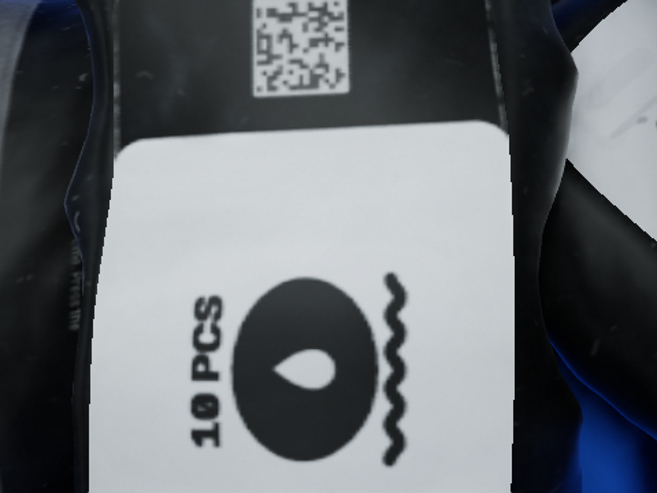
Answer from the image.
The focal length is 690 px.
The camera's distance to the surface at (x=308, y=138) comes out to 94mm.
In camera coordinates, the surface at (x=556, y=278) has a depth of 110mm.
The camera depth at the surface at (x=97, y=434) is 91mm.
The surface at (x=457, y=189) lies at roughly 91mm from the camera.
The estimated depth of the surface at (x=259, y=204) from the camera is 94mm.
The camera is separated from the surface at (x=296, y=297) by 91mm.
